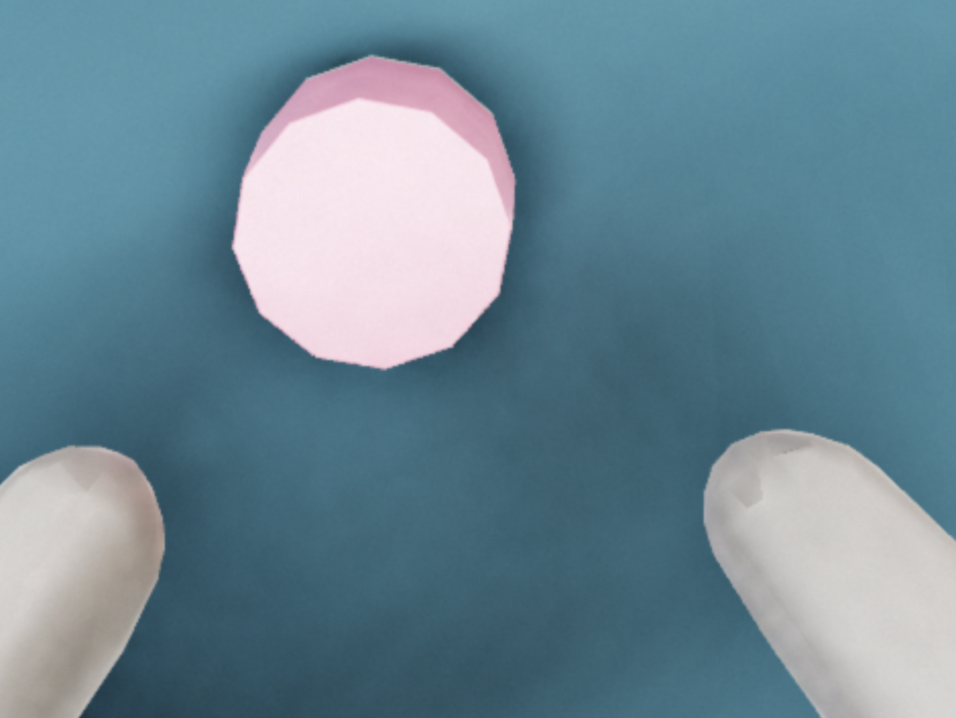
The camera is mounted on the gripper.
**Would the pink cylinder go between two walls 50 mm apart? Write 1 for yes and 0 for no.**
1

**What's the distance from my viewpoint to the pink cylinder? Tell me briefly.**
It's roughly 129 mm from the lens.

